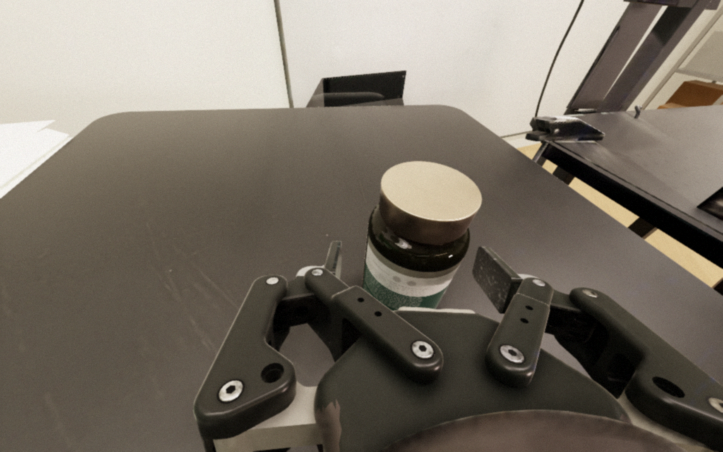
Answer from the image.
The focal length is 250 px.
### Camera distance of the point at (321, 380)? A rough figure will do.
7 centimetres

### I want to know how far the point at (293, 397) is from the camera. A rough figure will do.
7 centimetres

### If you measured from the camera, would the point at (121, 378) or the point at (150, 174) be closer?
the point at (121, 378)

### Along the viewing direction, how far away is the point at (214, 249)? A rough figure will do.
24 centimetres

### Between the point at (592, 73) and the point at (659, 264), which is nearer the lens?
the point at (659, 264)

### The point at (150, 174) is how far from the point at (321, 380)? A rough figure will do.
38 centimetres

